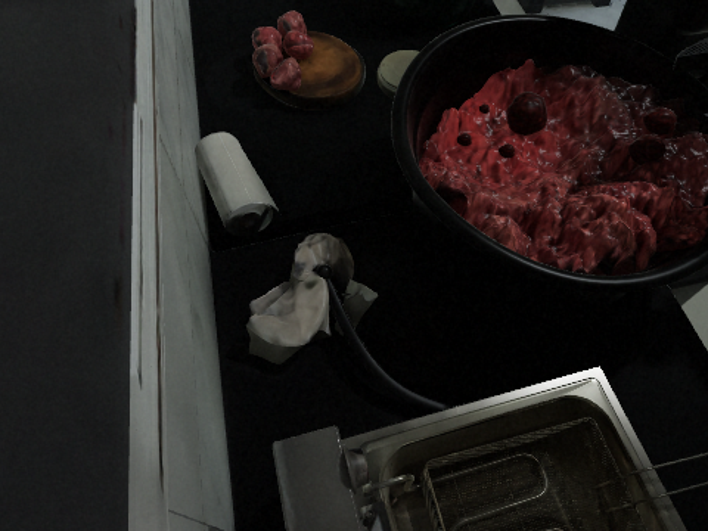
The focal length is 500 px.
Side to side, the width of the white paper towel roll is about 9.2 cm.
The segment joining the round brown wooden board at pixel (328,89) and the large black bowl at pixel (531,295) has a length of 63.7 cm.
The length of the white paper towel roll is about 20.5 cm.
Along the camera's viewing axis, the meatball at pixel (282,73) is 104.7 cm out.
